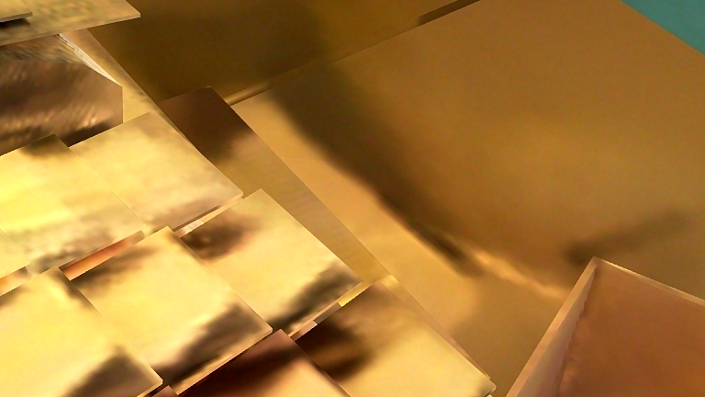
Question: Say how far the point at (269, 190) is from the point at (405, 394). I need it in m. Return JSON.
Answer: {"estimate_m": 1.030}

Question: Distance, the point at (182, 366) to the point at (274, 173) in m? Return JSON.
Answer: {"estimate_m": 1.067}

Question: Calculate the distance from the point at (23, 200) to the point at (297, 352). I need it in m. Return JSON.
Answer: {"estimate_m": 0.194}

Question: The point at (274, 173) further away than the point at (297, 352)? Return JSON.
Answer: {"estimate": true}

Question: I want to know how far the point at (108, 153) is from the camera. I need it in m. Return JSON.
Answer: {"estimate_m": 0.911}

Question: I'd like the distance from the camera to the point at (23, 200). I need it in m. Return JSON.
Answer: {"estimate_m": 0.834}

